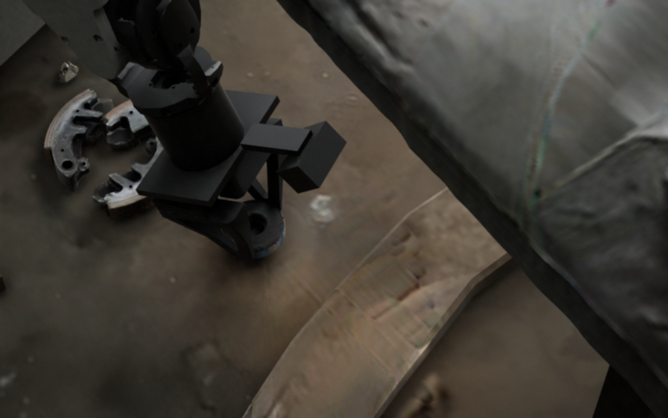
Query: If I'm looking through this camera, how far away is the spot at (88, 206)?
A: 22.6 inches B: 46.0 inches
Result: B
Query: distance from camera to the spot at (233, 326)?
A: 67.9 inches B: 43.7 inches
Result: B
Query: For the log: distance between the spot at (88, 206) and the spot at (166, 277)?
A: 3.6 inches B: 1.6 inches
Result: A
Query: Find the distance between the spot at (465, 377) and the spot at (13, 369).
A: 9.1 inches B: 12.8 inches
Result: B
